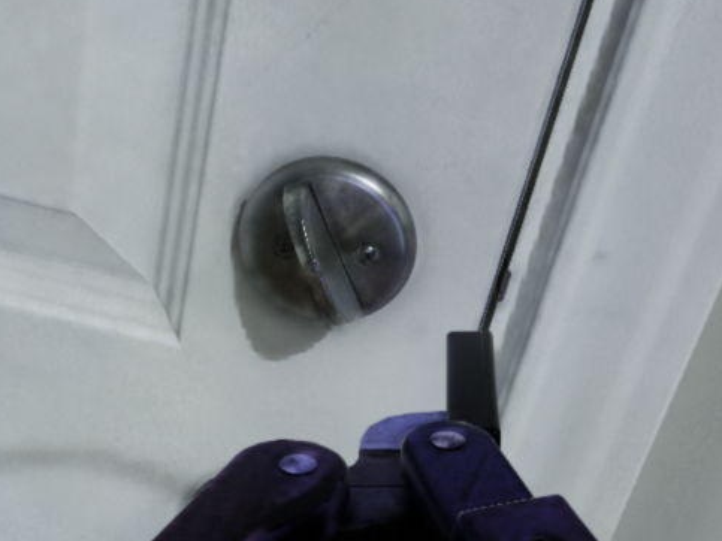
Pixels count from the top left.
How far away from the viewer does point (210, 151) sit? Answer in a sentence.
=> The distance from the camera to point (210, 151) is 34.1 cm.
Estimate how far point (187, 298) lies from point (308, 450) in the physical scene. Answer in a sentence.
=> The real-world distance between point (308, 450) and point (187, 298) is approximately 25.5 cm.
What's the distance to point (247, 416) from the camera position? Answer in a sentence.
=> The distance from the camera to point (247, 416) is 38.7 cm.
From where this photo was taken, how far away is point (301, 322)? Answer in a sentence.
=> The distance between the lens and point (301, 322) is 36.6 cm.
